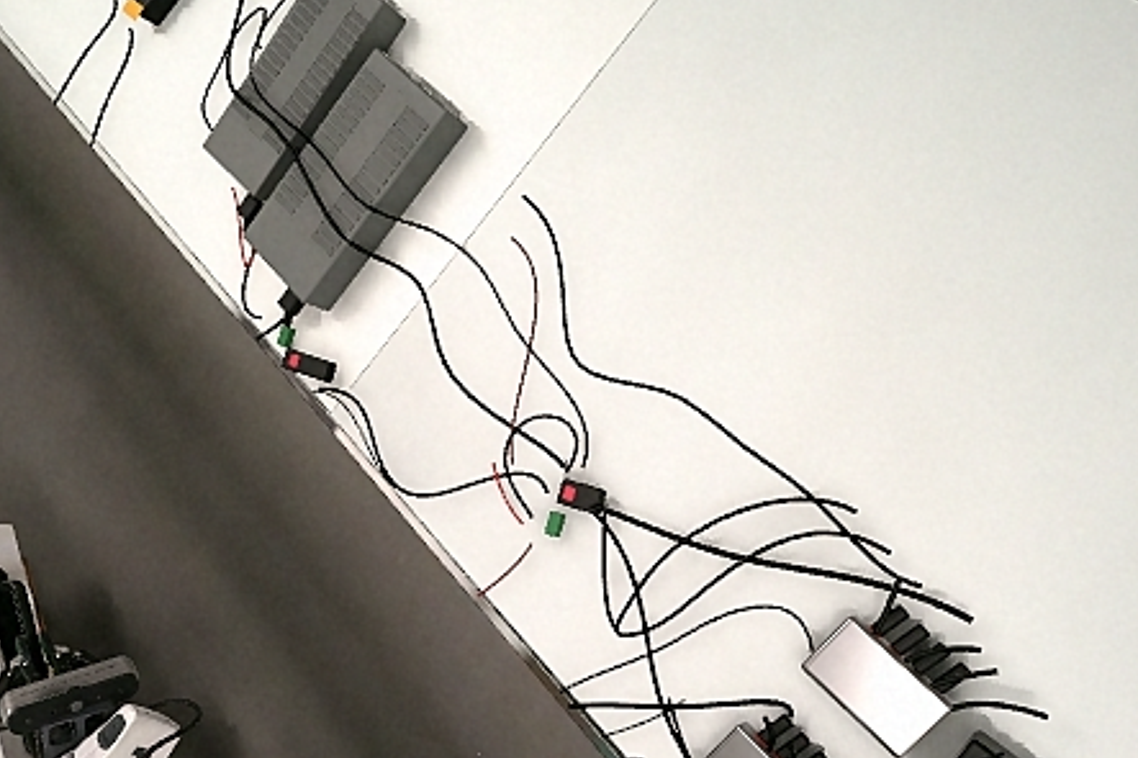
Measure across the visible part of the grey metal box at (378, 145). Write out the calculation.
True size ≈ 15.4 cm
Edges: (329, 212), (423, 86)
Apparent size = √((423 - 329)² + (212 - 86)²) = 157 px
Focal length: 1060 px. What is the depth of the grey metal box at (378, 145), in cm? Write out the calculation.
Distance = focal length × true size / apparent size = 1060 × 15.4 / 157 = 104.0 cm
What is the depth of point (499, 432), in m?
1.025
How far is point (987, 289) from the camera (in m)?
0.827
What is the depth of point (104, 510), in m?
1.270
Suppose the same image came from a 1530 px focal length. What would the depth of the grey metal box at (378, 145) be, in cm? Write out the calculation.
Distance = focal length × true size / apparent size = 1530 × 15.4 / 157 = 150.1 cm
